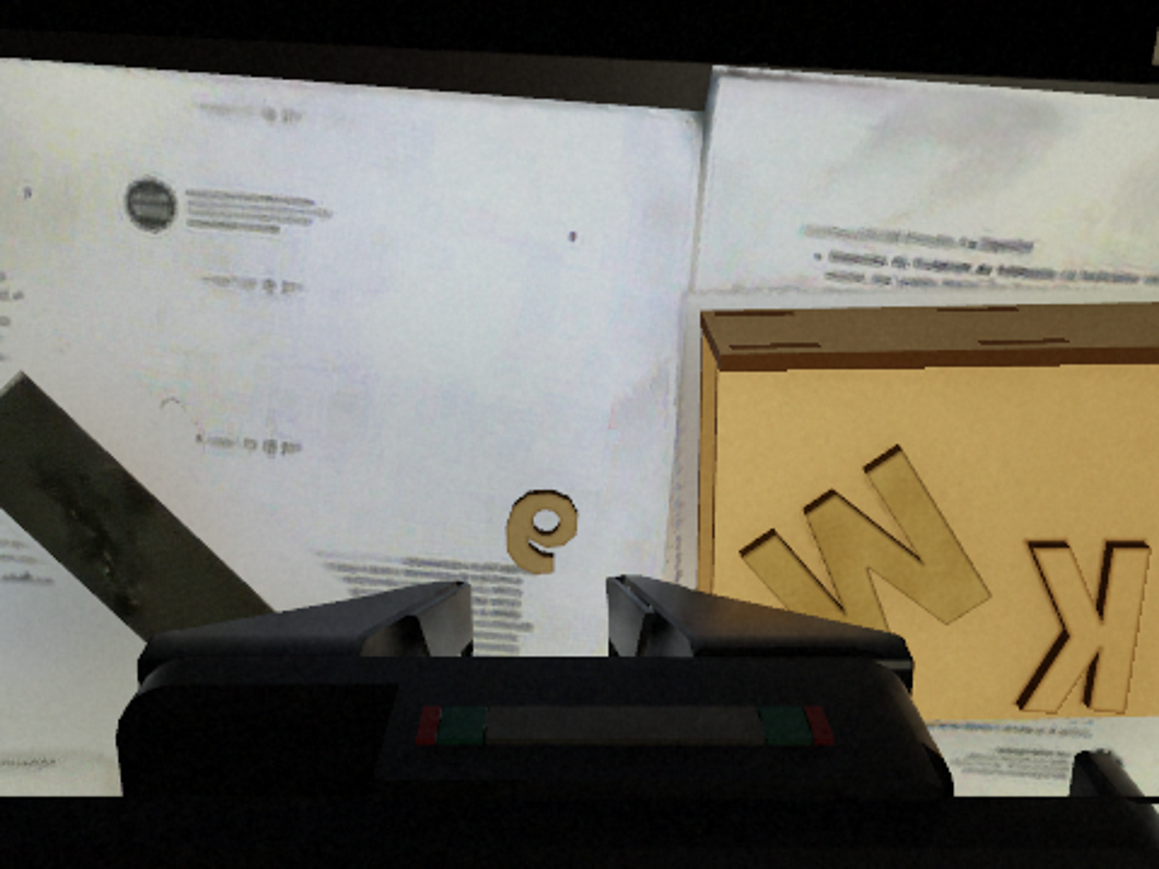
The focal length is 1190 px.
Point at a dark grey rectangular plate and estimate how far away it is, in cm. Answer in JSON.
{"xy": [155, 544], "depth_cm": 23.1}
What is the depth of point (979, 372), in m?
0.193
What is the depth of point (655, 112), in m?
0.209
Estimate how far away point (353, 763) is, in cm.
10.6
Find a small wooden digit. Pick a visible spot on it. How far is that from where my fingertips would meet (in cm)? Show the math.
Where the fingertips would meet: pixel (545, 626), depth ≈ 18.9 cm
Small wooden digit: pixel (517, 544), depth ≈ 22.9 cm
Ahead = object depth - fingertip depth = 22.9 - 18.9 = 4.0 cm
Right of the fingertips ≈ -0.6 cm
Down from the fingertips ≈ -0.9 cm
Straight-line distance = √(ahead² + right² + down²) = √(4.0² + (-0.6)² + (-0.9)²) = 4.1 cm
